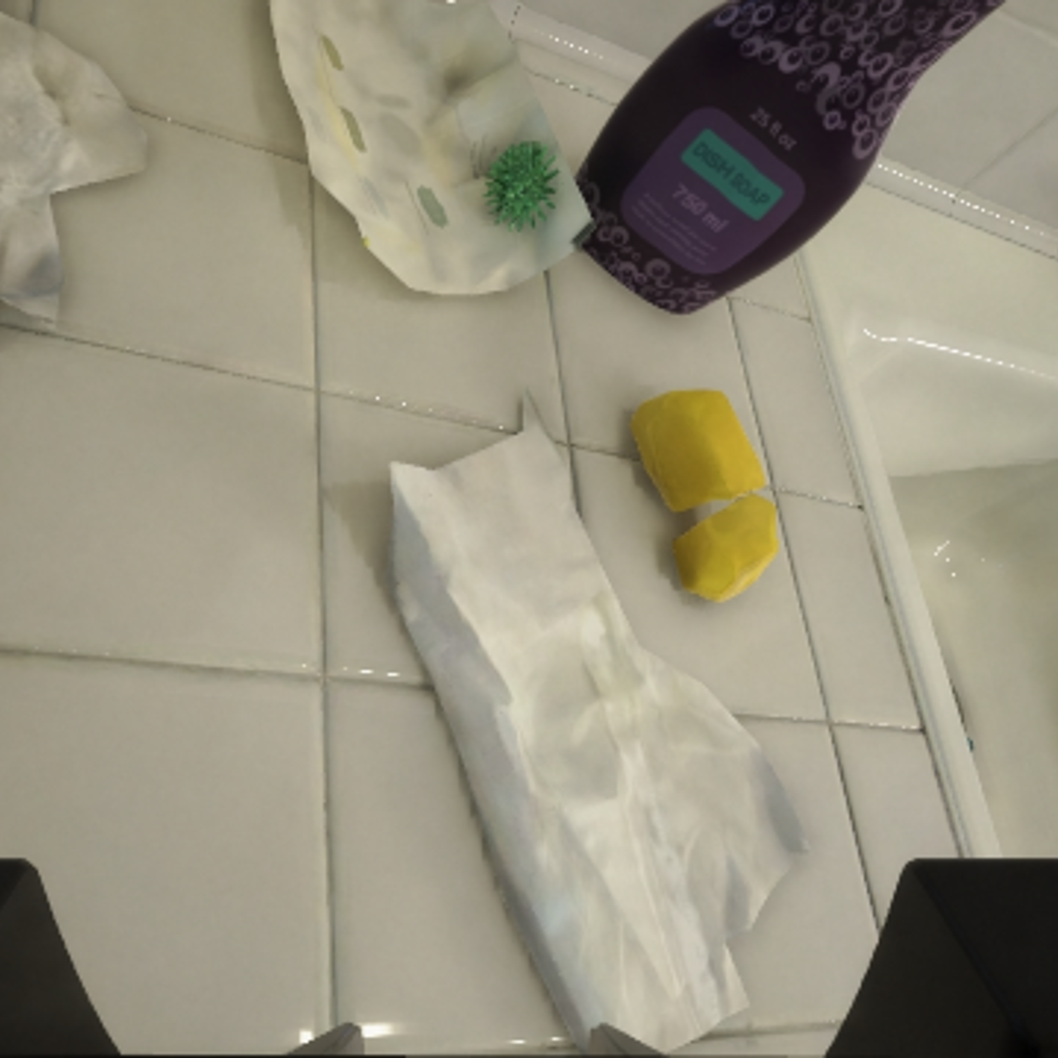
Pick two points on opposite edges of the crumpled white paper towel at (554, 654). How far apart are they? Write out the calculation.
Physical size ~ 21.3 cm
Edges: (461, 458), (727, 1016)
Size in pixels = sqrt((727 - 461)**2 + (1016 - 458)**2) = 618 px
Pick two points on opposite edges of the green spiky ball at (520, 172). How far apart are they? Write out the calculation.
Physical size ~ 3.5 cm
Edges: (517, 220), (523, 141)
Size in pixels = sqrt((523 - 517)**2 + (220 - 141)**2) = 79 px
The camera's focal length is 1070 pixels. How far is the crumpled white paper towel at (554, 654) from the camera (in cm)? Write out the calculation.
Distance = focal length * physical size / size in pixels = 1070 * 21.3 / 618 = 36.9 cm
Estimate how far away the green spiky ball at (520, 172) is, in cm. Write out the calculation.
Distance = focal length * physical size / size in pixels = 1070 * 3.5 / 79 = 47.4 cm
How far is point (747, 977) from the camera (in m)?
0.367
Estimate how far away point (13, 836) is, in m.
0.280
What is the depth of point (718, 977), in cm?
35.8
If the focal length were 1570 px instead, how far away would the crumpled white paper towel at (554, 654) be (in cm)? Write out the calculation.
Distance = focal length * physical size / size in pixels = 1570 * 21.3 / 618 = 54.1 cm
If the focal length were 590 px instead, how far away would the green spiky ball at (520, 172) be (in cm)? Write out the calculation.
Distance = focal length * physical size / size in pixels = 590 * 3.5 / 79 = 26.1 cm
